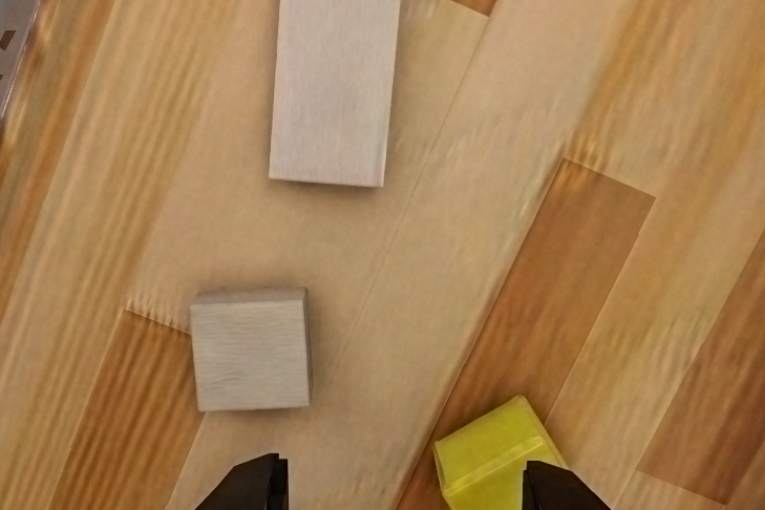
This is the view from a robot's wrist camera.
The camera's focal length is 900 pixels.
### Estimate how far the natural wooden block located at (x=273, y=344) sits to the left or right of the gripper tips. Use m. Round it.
For the natural wooden block located at (x=273, y=344): 0.03 metres to the left.

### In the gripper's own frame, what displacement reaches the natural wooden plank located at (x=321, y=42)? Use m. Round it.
In the end effector's own frame, reaching the natural wooden plank located at (x=321, y=42) takes a move of 0.02 metres to the left, 0.10 metres up and 0.04 metres forward.

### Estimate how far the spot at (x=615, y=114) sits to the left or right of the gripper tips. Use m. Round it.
For the spot at (x=615, y=114): 0.06 metres to the right.

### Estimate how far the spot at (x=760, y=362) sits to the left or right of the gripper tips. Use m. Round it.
For the spot at (x=760, y=362): 0.10 metres to the right.

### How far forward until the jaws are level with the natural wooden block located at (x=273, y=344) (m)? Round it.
The natural wooden block located at (x=273, y=344) is 0.04 metres ahead.

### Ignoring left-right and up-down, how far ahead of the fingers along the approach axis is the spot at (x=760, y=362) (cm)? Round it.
That'd be 6 centimetres.

